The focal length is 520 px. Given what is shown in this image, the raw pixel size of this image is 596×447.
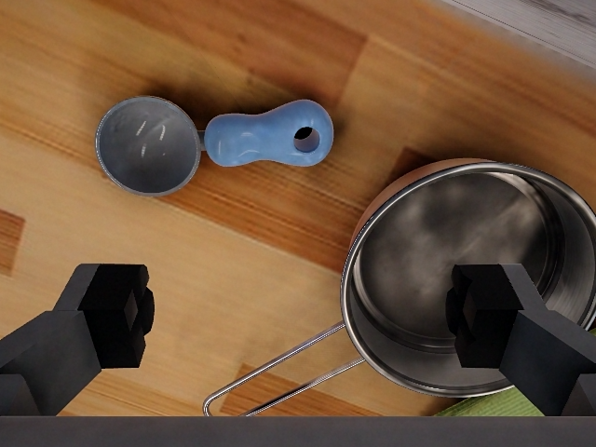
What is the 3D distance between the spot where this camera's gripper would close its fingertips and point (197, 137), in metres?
0.082

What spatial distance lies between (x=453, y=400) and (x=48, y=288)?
191 millimetres

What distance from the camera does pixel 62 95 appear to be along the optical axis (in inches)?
7.71

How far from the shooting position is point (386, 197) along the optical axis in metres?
0.194

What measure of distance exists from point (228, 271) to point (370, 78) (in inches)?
3.83

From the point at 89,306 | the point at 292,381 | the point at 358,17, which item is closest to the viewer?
the point at 89,306

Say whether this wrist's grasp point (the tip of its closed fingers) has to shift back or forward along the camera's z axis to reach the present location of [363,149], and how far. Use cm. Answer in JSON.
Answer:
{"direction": "forward", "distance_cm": 7.6}

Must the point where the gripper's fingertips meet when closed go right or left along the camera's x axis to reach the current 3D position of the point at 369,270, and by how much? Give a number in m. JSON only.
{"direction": "right", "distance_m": 0.029}

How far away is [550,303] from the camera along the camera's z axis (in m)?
0.217

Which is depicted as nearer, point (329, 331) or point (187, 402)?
point (329, 331)

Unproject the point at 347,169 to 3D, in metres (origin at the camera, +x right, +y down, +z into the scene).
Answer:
(0.020, -0.021, 0.205)

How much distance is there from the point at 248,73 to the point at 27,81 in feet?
0.269

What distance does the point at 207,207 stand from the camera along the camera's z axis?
212 mm

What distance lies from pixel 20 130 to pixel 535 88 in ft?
0.640

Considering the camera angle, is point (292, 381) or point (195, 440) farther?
point (292, 381)

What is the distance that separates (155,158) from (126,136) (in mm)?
13

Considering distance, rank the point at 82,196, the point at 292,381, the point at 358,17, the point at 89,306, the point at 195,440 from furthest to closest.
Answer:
the point at 292,381, the point at 82,196, the point at 358,17, the point at 89,306, the point at 195,440

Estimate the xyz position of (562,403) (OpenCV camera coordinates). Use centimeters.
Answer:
(5.1, 3.5, 10.2)

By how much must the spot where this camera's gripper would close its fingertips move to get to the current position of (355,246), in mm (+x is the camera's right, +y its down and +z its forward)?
(20, -6, 60)

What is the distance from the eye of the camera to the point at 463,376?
0.711 feet

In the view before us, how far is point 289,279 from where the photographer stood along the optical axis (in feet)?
0.734

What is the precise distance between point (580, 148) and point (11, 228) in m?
0.230

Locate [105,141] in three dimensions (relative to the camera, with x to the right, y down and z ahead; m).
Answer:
(-0.069, -0.029, 0.187)

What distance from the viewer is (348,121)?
0.198 m

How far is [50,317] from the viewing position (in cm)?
10.3

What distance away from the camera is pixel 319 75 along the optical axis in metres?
0.192

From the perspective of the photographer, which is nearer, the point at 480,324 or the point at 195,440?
the point at 195,440
